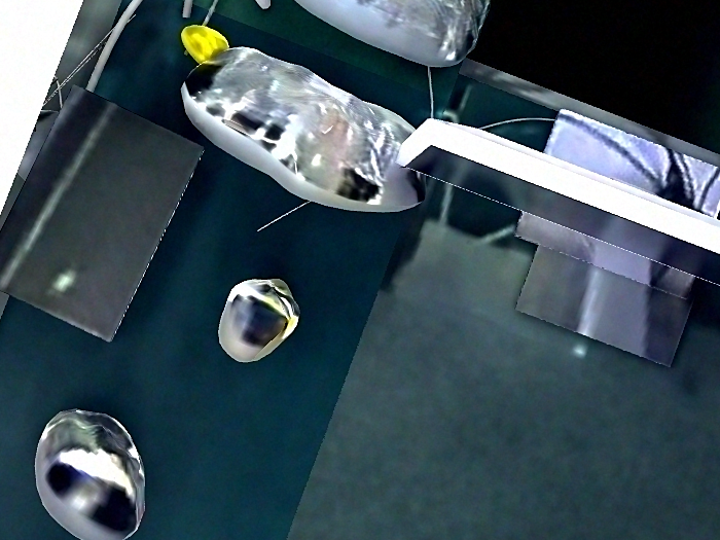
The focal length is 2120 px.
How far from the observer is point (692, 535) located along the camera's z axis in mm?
2541

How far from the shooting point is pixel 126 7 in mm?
2518

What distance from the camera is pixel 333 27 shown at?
2534 millimetres

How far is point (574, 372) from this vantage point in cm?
253.9

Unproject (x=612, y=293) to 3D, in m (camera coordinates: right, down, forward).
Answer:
(0.303, 0.028, 2.537)

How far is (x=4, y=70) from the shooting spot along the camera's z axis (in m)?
1.421

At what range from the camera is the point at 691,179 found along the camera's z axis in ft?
8.348

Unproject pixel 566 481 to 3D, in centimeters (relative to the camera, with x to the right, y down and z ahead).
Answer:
(24.6, 25.3, 253.3)

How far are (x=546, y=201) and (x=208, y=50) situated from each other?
1.474 feet

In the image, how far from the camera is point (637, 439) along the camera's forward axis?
8.336 ft

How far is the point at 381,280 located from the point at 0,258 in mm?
467

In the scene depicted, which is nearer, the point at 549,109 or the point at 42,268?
the point at 42,268

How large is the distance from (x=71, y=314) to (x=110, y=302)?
44mm

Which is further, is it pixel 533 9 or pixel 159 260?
pixel 533 9

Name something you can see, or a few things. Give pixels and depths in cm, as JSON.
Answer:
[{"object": "dark grey rectangular slab", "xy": [81, 266], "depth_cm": 232.4}]

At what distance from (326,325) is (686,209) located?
0.530 metres

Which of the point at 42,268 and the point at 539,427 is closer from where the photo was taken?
the point at 42,268

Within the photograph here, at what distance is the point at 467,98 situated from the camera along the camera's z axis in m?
2.542
